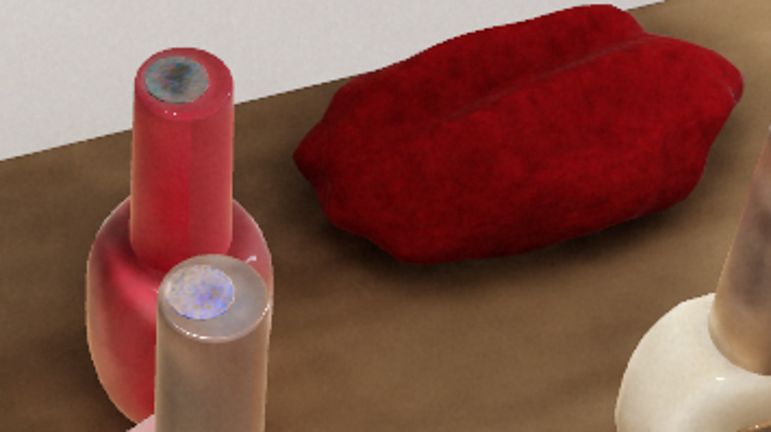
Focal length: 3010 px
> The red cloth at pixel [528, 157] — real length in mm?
The length of the red cloth at pixel [528, 157] is about 77 mm.
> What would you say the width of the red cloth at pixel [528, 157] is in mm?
The real width of the red cloth at pixel [528, 157] is roughly 37 mm.
